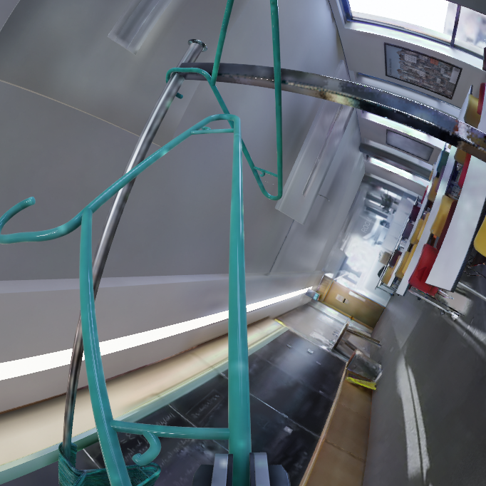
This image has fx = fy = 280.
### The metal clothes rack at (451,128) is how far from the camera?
218 millimeters

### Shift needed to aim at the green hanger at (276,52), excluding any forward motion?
right by 39 millimeters and up by 286 millimeters

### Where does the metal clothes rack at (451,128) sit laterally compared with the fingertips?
right by 227 millimeters

